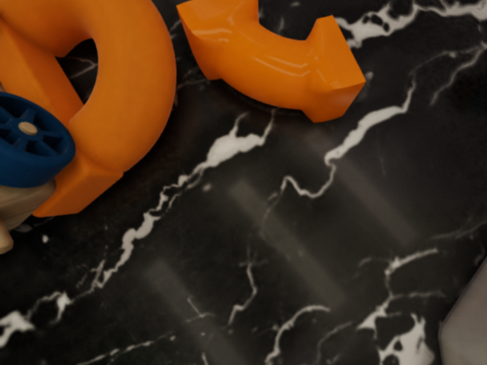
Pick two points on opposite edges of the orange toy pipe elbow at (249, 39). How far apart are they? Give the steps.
Physical size ≈ 7.8 cm
Edges: (177, 11), (364, 85)
Size in pixels = √((364 − 177)² + (85 − 11)²) = 201 px
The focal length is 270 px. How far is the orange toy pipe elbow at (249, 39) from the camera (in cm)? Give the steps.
Depth = focal length × physical size ÷ size in pixels = 270 × 7.8 ÷ 201 = 10.5 cm
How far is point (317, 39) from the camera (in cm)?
10.9
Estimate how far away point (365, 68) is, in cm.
14.2
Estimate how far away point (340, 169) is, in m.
0.132
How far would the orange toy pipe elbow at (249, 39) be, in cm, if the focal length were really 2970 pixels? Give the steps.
Depth = focal length × physical size ÷ size in pixels = 2970 × 7.8 ÷ 201 = 115.3 cm
